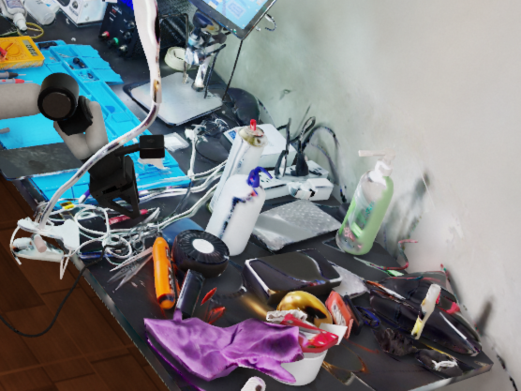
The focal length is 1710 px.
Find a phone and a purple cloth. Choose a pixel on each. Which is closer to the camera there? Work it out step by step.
Phone: pixel (61, 157), depth ≈ 297.9 cm
Purple cloth: pixel (254, 338), depth ≈ 265.8 cm
Comparison: 265.8 < 297.9
Closer: purple cloth
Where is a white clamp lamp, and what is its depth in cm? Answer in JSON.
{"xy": [151, 47], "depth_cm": 280.8}
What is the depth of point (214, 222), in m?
2.889
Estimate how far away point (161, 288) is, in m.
2.737
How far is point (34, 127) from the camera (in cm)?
304.1
